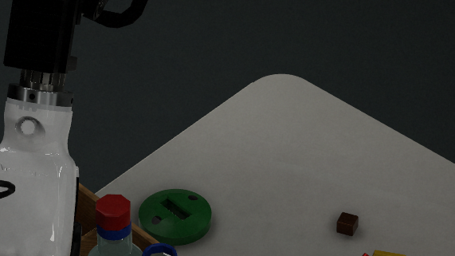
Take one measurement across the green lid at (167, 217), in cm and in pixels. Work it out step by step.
Real size ~ 6.6 cm
Endpoints: (138, 217), (211, 217)
Size in pixels = 211 - 138 = 73 px
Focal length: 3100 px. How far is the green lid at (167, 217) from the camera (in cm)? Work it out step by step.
Depth = focal length * real size / size in pixels = 3100 * 6.6 / 73 = 280.3 cm
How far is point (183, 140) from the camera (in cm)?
288.4
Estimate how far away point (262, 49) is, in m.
4.12
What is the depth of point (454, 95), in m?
4.03
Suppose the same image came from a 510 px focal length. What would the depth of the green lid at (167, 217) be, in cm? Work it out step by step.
Depth = focal length * real size / size in pixels = 510 * 6.6 / 73 = 46.1 cm
